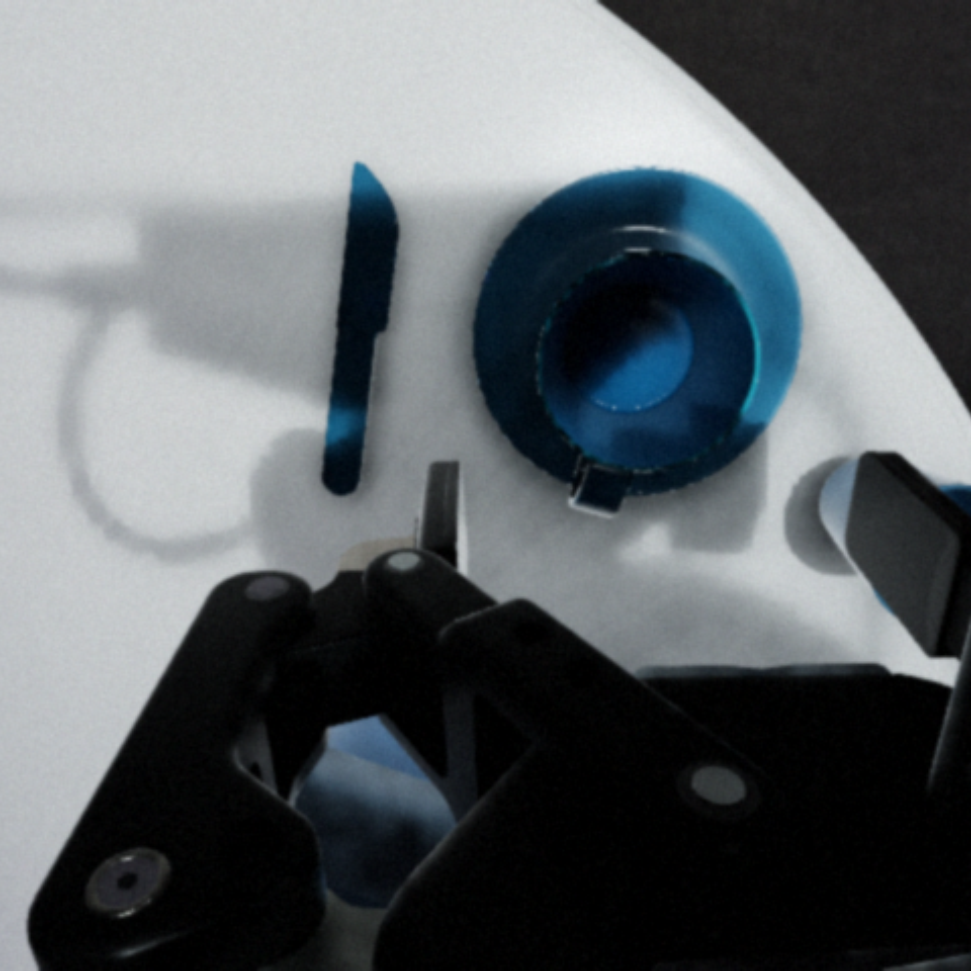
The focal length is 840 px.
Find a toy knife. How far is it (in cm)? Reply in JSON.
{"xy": [365, 284], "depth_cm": 26.0}
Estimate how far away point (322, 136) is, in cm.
25.1
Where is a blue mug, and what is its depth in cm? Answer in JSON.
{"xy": [676, 324], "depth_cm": 25.4}
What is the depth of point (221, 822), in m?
0.076
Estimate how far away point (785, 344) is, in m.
0.252
